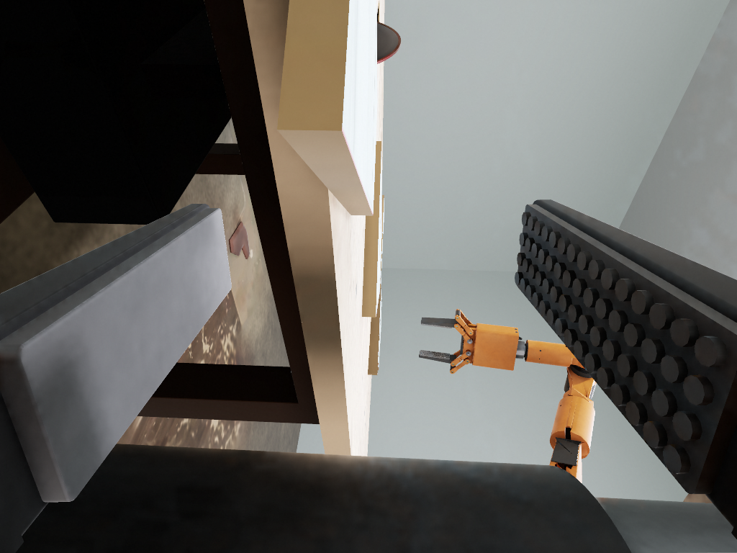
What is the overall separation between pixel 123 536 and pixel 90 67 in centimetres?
51.9

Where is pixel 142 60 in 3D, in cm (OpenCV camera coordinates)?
(-28.7, -27.4, 55.6)

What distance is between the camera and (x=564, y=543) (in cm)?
11.1

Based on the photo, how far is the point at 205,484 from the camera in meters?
0.129

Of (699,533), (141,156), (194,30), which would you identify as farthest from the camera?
(194,30)

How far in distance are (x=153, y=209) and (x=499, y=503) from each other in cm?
59.9

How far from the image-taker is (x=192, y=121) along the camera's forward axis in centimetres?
69.9

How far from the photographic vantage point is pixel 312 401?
27.45 inches

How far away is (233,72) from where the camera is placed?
348 millimetres

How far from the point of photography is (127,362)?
2.39 inches

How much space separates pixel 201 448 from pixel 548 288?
0.138 meters

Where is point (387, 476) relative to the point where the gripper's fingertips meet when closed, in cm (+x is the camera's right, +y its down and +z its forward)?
(0.5, 7.3, 2.4)

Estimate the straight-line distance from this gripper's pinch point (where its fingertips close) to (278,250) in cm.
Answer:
37.9

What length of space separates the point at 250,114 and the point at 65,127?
30.2 centimetres

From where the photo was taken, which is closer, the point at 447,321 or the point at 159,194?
the point at 159,194

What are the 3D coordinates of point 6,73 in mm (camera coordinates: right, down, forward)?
(-397, -222, 479)

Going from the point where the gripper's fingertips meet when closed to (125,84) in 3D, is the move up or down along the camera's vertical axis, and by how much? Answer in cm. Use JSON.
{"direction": "up", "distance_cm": 21.8}

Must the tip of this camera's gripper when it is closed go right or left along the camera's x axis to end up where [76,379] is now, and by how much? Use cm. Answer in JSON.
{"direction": "left", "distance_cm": 3.4}

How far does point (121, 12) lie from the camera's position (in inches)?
20.09

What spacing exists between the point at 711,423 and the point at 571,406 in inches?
31.42

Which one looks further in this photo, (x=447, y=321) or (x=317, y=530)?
(x=447, y=321)

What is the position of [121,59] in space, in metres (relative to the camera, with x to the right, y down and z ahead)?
(-0.289, -0.254, 0.512)

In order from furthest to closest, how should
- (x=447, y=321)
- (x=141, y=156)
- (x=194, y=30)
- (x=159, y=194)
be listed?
(x=447, y=321) → (x=194, y=30) → (x=159, y=194) → (x=141, y=156)

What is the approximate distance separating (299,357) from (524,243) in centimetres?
54.7

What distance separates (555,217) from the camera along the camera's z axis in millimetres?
87

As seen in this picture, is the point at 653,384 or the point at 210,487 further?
the point at 210,487

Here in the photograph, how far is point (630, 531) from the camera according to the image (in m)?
0.128
